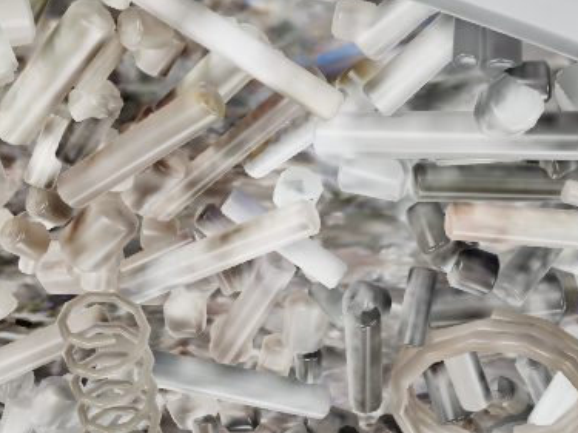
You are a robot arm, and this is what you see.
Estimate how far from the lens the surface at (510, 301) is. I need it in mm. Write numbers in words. One hundred thirty-two millimetres.
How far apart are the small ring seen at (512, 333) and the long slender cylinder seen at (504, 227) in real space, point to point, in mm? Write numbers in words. Sixteen millimetres.
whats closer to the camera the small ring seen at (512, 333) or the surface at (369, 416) The small ring seen at (512, 333).
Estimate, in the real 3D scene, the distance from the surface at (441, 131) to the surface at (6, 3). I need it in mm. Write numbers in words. Forty-five millimetres.
